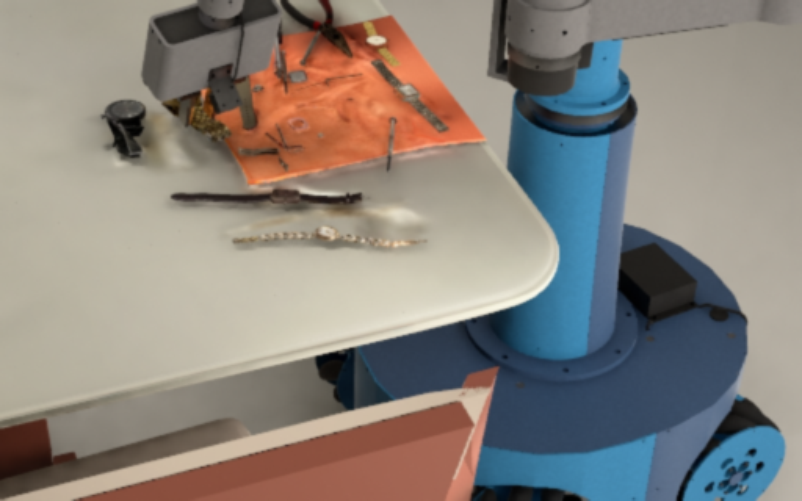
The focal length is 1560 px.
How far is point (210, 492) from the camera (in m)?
0.998
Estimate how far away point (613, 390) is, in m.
2.145
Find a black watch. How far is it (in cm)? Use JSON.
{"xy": [122, 113], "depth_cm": 171.8}
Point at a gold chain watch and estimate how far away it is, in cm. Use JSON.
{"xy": [326, 230], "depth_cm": 157.8}
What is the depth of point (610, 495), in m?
2.116
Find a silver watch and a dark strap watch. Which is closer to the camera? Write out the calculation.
Silver watch: at (411, 93), depth: about 178.8 cm
Dark strap watch: at (292, 194), depth: about 162.4 cm
Comparison: 162.4 < 178.8
Closer to the camera: dark strap watch
